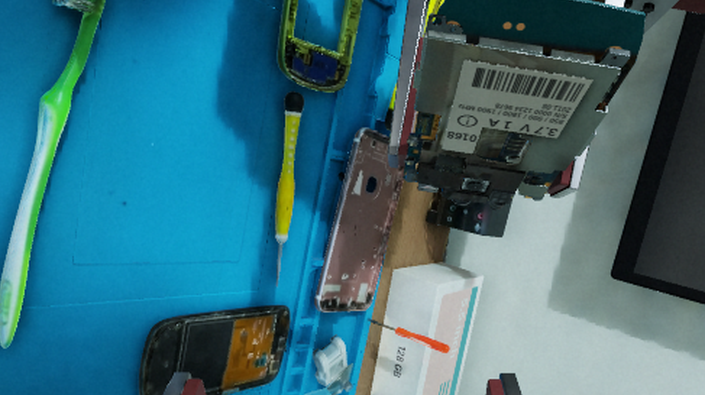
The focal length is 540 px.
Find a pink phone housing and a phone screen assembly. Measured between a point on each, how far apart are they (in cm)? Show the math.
Pink phone housing: pixel (369, 151), depth ~ 40.2 cm
Phone screen assembly: pixel (229, 352), depth ~ 35.2 cm
Gap in the image plane ~ 16.6 cm
Depth gap = 40.2 - 35.2 = 5.0 cm
Total distance = sqrt(gap in the image plane**2 + depth gap**2) = sqrt(16.6**2 + 5.0**2) = 17.3 cm
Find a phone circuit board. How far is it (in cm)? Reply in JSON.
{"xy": [518, 12], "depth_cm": 12.5}
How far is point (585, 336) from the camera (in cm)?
51.9
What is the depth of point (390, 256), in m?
0.484
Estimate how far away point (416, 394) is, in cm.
48.8
